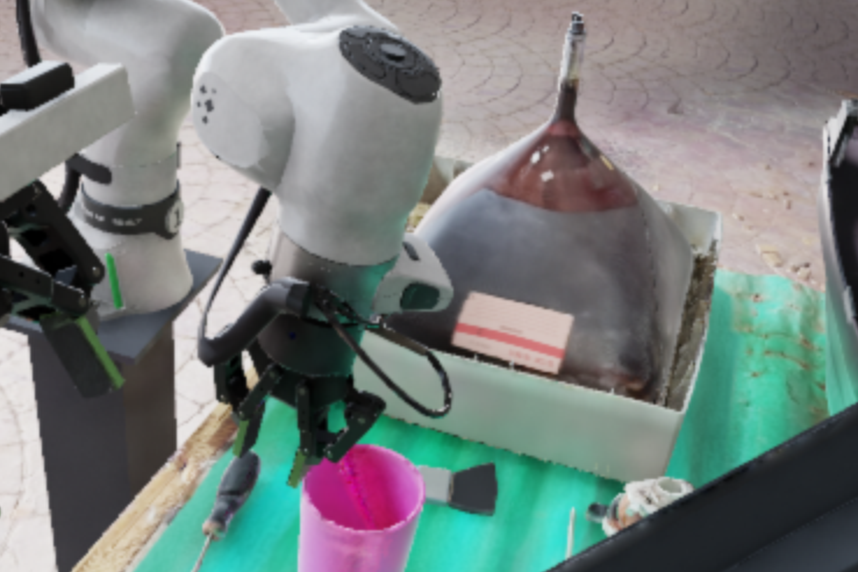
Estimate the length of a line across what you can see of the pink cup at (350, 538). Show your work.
Real size ≈ 9.3 cm
Endpoints: (300, 525), (409, 554)
Apparent size = √((409 - 300)² + (554 - 525)²) = 113 px
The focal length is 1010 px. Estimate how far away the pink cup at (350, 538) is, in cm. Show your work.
Depth = focal length × real size / apparent size = 1010 × 9.3 / 113 = 83.1 cm
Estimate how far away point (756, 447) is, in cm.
113.4
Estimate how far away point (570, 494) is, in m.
1.04
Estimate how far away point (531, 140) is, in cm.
114.3
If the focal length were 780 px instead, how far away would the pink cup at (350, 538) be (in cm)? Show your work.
Depth = focal length × real size / apparent size = 780 × 9.3 / 113 = 64.2 cm
